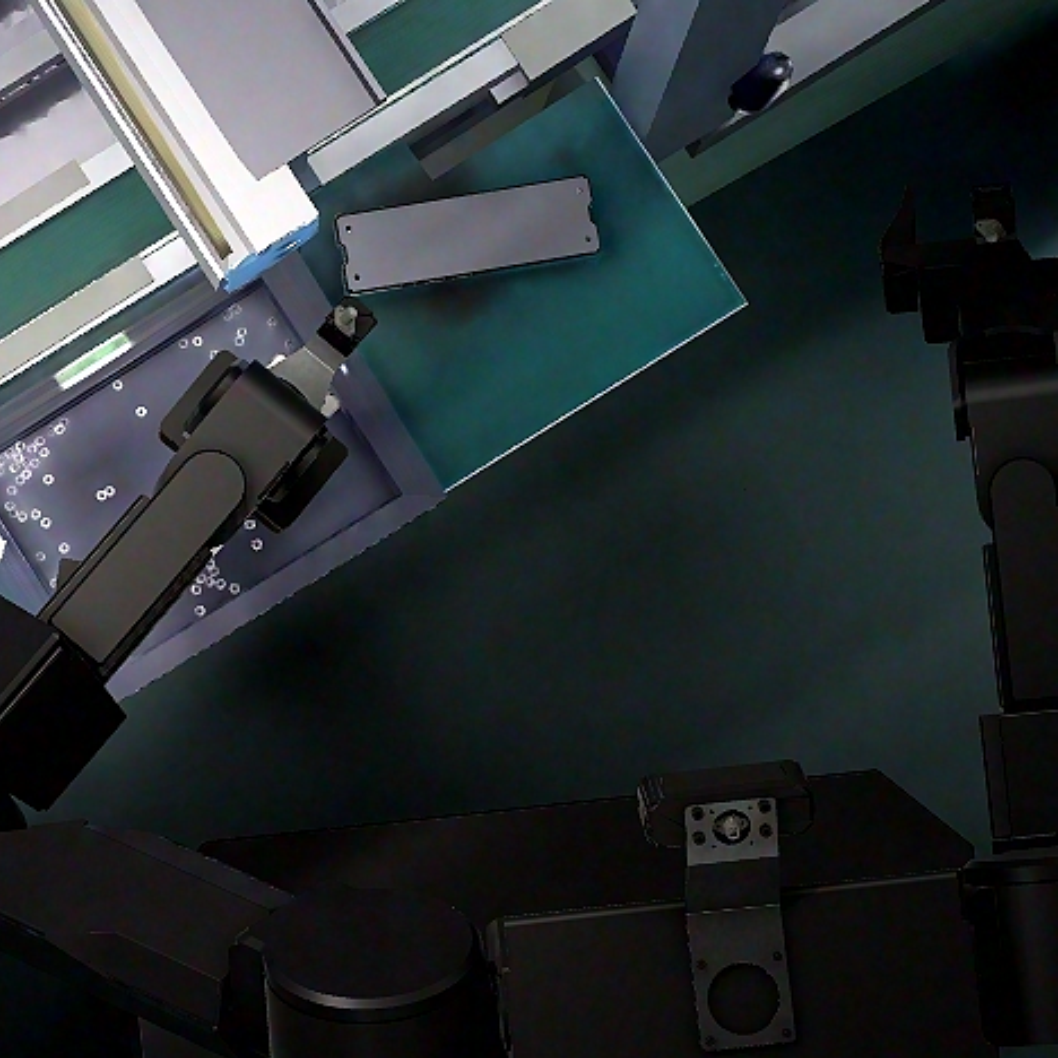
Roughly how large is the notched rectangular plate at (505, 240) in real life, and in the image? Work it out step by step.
True span ≈ 16.0 cm
Edges: (346, 254), (592, 214)
Span in pixels = √((592 - 346)² + (254 - 214)²) = 249 px
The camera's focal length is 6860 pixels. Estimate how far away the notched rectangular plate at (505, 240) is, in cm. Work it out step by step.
Distance from the camera = focal length · true span / span in pixels = 6860 · 16.0 / 249 = 440.8 cm
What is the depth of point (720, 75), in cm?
433.6
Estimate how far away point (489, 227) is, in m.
4.385
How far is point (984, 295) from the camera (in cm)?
426.0
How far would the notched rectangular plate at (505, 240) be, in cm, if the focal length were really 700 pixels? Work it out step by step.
Distance from the camera = focal length · true span / span in pixels = 700 · 16.0 / 249 = 45.0 cm
